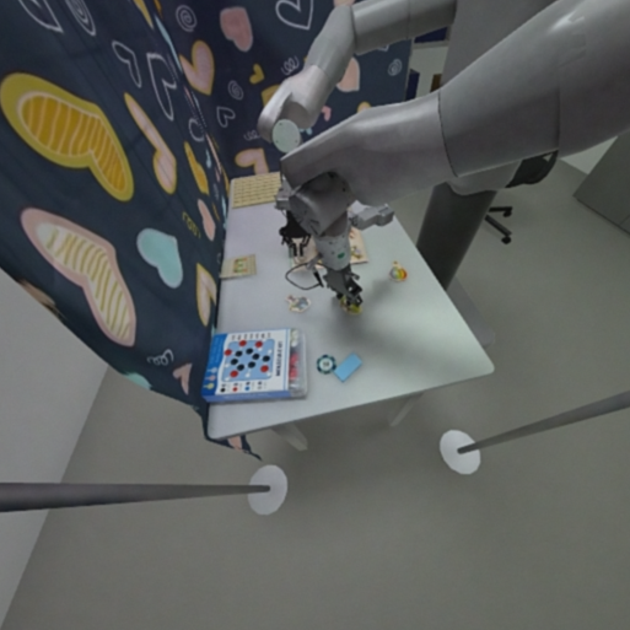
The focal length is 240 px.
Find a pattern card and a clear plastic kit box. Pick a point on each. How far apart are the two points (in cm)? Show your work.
Pattern card: pixel (231, 268), depth ≈ 66.1 cm
Clear plastic kit box: pixel (283, 393), depth ≈ 43.3 cm
Gap in the image plane ≈ 32.4 cm
Depth gap = 66.1 - 43.3 = 22.8 cm
Straight-line distance = √(gap in the image plane² + depth gap²) = √(32.4² + 22.8²) = 39.6 cm
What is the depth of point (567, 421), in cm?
50.4
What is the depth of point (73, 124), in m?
0.25
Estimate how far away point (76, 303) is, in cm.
19.2
